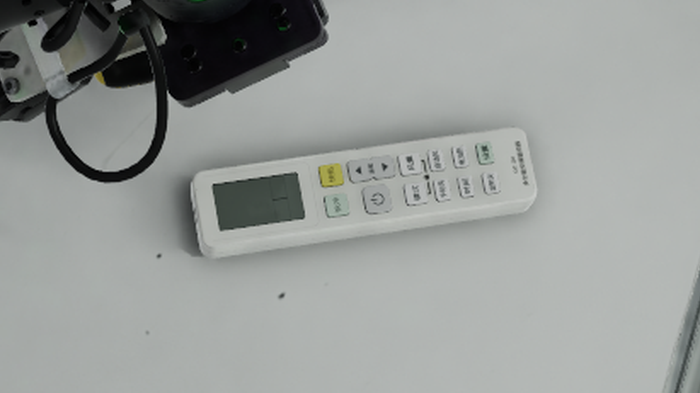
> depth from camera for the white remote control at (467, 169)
approx. 1066 millimetres
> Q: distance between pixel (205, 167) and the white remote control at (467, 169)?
approx. 116 millimetres
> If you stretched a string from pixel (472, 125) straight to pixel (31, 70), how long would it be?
approx. 227 millimetres
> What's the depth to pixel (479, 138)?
approx. 1071 millimetres
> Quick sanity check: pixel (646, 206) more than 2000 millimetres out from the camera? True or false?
false
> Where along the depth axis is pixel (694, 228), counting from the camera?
approx. 1090 millimetres
